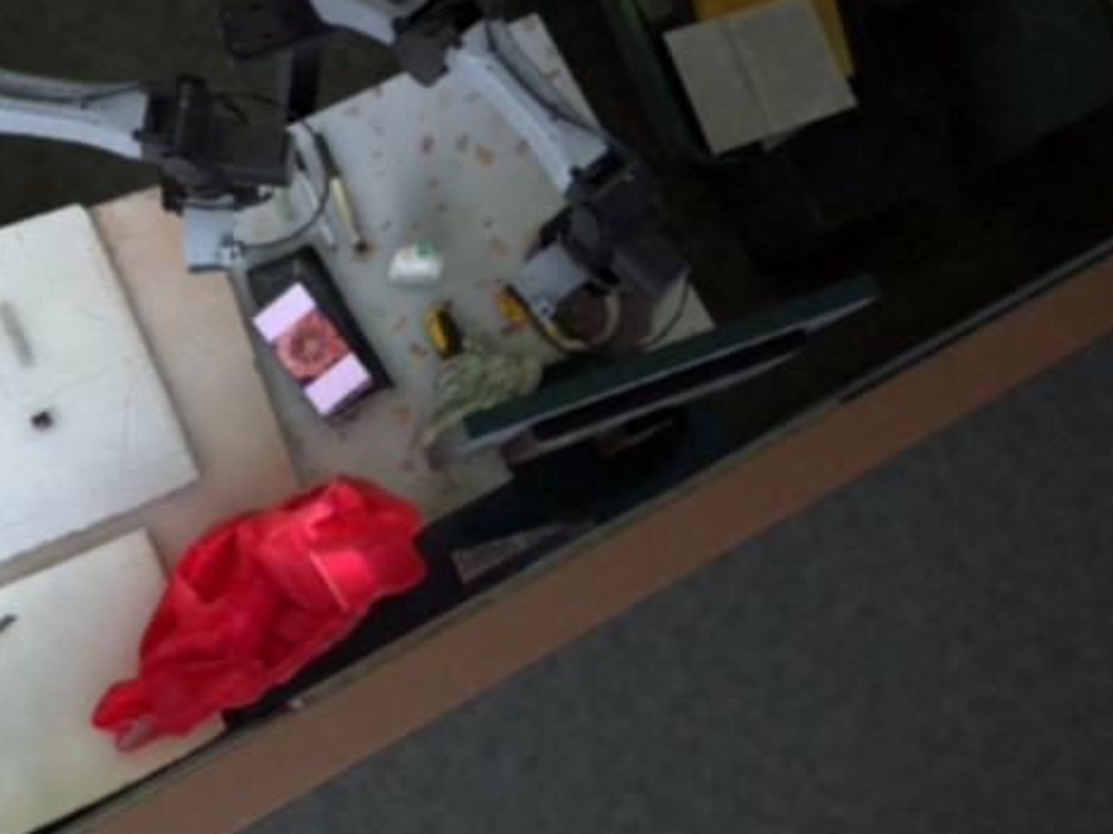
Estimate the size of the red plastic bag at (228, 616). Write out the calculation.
True size ≈ 37.9 cm
Endpoints: (90, 720), (393, 493)
Size in the image = sqrt((393 - 90)^2 + (720 - 493)^2) = 379 px
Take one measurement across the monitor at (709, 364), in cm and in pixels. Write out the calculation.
True size ≈ 44.1 cm
Endpoints: (507, 466), (876, 281)
Size in the image = sqrt((876 - 507)^2 + (466 - 281)^2) = 413 px
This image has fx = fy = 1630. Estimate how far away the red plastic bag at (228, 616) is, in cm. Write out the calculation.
Distance = focal length * true size / size in the image = 1630 * 37.9 / 379 = 163.0 cm
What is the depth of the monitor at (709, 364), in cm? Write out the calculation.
Distance = focal length * true size / size in the image = 1630 * 44.1 / 413 = 174.1 cm
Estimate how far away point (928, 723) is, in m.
2.529
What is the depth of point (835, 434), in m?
1.587
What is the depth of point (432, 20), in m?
1.672
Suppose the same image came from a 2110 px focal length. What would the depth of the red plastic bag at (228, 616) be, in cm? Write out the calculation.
Distance = focal length * true size / size in the image = 2110 * 37.9 / 379 = 211.0 cm
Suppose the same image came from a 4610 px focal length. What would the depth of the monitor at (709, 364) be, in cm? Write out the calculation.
Distance = focal length * true size / size in the image = 4610 * 44.1 / 413 = 492.3 cm
